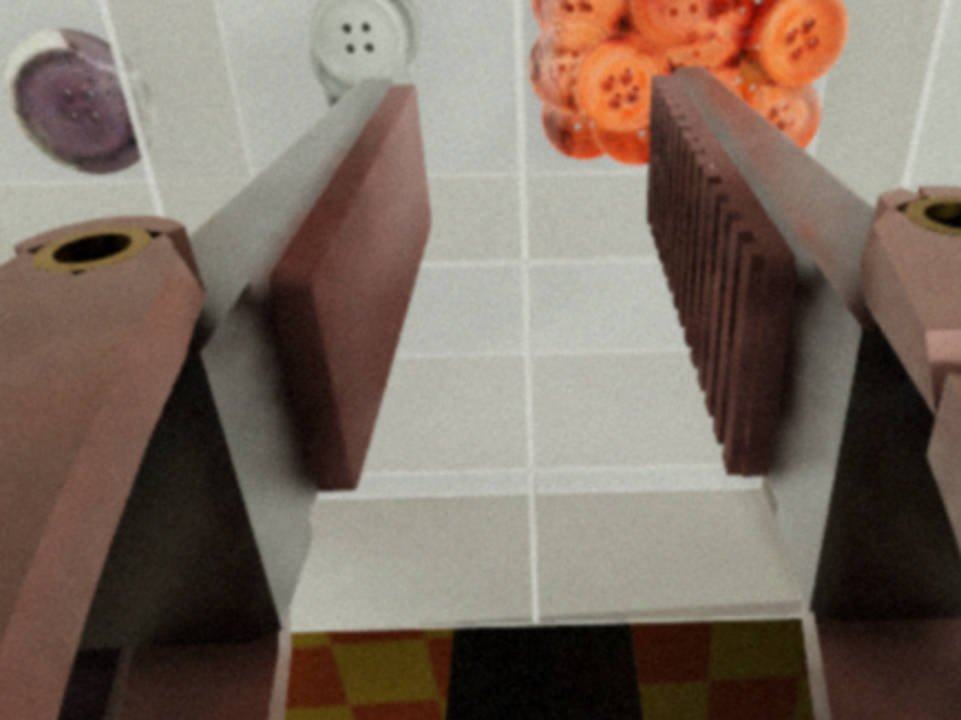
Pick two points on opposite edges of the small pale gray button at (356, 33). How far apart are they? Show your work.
Physical size: about 1.7 cm
Edge pixels: (311, 42), (403, 25)
Size in pixels = sqrt((403 - 311)^2 + (42 - 25)^2) = 94 px
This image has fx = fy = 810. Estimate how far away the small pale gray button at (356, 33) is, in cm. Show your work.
Depth = focal length * physical size / size in pixels = 810 * 1.7 / 94 = 14.6 cm
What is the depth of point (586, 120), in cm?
16.8
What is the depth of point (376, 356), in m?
0.07
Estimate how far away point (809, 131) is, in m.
0.17
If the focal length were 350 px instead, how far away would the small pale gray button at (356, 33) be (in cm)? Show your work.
Depth = focal length * physical size / size in pixels = 350 * 1.7 / 94 = 6.3 cm
